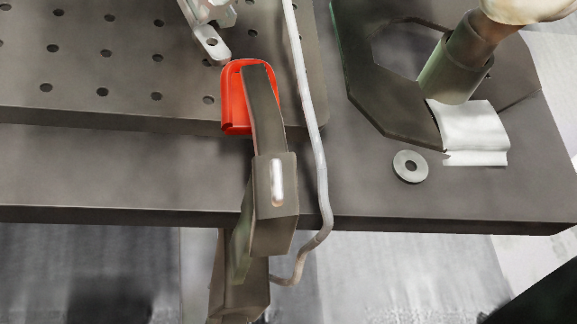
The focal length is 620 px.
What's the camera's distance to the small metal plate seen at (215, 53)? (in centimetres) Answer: The depth is 32.2 centimeters.
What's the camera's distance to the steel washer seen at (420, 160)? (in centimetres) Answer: The depth is 33.4 centimeters.
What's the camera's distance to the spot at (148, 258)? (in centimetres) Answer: The depth is 117.0 centimeters.
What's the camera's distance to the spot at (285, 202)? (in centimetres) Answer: The depth is 24.9 centimeters.
